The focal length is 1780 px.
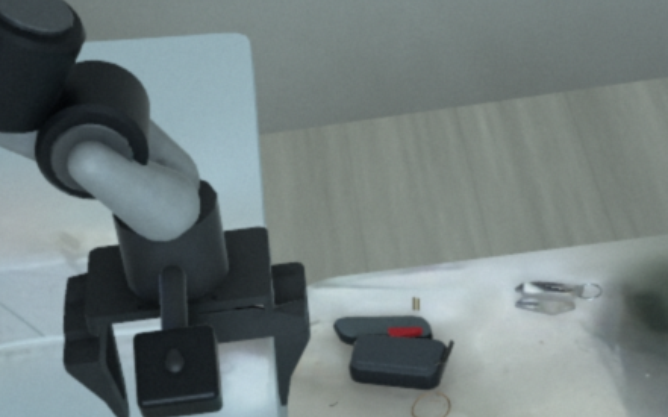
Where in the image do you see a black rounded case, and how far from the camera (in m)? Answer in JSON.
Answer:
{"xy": [412, 370], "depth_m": 1.215}

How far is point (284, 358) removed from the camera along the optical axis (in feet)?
3.236

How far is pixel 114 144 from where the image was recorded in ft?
2.946

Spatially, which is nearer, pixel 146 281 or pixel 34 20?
pixel 34 20

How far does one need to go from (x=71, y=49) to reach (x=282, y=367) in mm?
228

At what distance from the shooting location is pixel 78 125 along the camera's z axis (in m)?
0.892

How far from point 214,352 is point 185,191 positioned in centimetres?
8.7

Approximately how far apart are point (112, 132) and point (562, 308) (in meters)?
0.478

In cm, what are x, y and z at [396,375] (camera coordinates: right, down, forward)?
(4.3, 11.4, 121.7)

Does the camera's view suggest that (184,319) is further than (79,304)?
No

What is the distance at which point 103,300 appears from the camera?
0.966 meters

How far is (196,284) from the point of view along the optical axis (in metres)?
0.955

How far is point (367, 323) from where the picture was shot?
1270 millimetres

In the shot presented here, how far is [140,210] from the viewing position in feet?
2.995

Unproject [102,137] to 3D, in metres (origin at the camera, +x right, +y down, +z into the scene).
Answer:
(-0.117, -0.036, 0.895)

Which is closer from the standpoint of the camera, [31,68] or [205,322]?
[31,68]

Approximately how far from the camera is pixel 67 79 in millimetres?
899

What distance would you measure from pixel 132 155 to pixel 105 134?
19 mm
